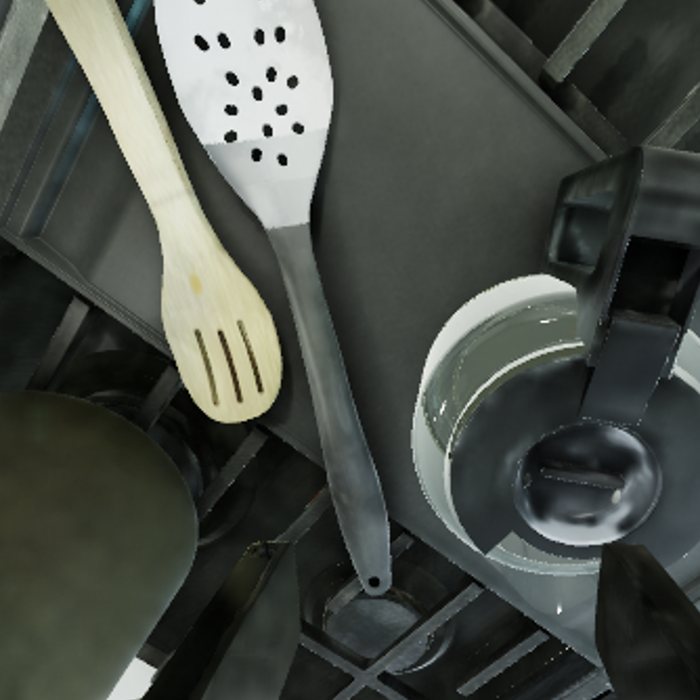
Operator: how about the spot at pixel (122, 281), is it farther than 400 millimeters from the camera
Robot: no
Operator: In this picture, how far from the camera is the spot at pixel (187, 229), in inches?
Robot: approx. 8.9 inches
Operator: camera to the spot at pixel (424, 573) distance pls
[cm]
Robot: approx. 31.9 centimeters
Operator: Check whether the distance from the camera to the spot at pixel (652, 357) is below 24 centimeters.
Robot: yes
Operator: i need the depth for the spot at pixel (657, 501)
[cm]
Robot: approx. 11.1 centimeters
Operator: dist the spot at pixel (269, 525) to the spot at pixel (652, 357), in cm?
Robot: approx. 31.7 centimeters
